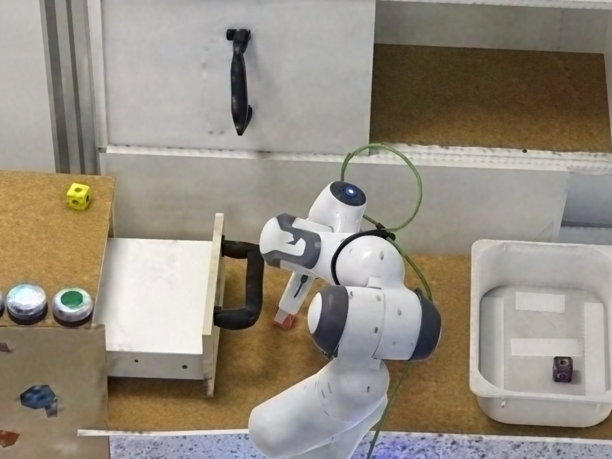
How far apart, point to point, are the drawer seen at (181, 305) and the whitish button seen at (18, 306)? ~0.35 m
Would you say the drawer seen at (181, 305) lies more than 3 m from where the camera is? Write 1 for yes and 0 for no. 1
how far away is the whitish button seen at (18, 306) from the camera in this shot ~4.17 m
